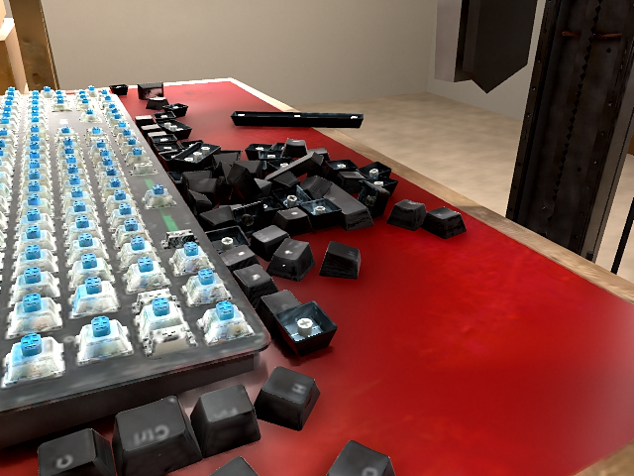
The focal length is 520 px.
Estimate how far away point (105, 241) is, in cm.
23.0
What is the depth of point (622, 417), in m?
0.16
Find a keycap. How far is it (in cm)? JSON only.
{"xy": [321, 184], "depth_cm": 29.9}
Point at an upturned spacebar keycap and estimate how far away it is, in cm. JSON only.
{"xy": [334, 120], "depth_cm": 45.7}
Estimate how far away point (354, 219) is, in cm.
27.8
